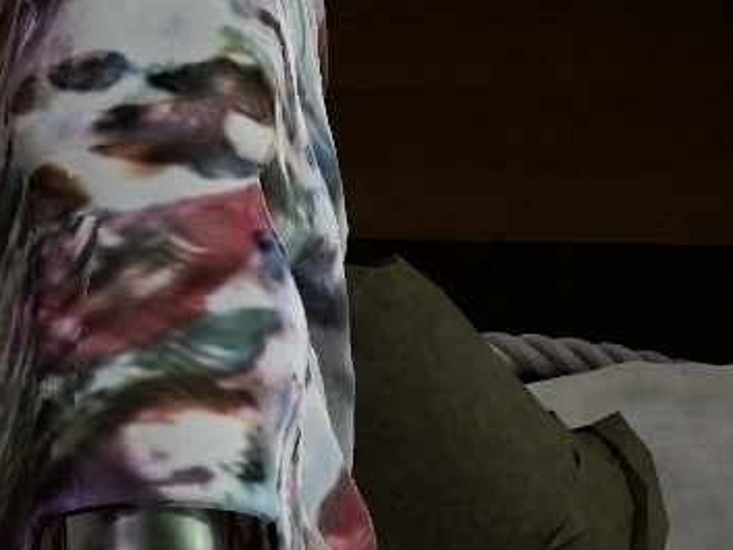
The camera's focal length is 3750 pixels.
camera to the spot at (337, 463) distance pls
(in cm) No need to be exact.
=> 57cm
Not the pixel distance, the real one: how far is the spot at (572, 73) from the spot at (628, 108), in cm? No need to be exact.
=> 4cm
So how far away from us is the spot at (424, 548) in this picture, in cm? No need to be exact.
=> 74cm
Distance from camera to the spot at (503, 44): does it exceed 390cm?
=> no
